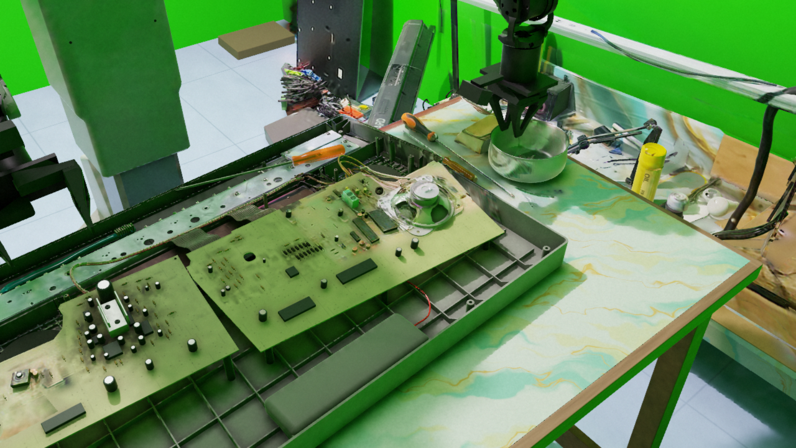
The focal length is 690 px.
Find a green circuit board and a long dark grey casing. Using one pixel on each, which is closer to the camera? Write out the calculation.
Green circuit board: pixel (102, 366), depth: about 74.3 cm
Long dark grey casing: pixel (416, 55), depth: about 240.3 cm
Comparison: 74.3 < 240.3
Closer to the camera: green circuit board
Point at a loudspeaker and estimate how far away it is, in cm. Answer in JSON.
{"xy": [428, 199], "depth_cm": 94.3}
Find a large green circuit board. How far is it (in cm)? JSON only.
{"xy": [316, 251], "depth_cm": 89.1}
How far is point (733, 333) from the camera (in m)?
1.568
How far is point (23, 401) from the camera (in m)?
0.709
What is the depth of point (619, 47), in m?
1.713
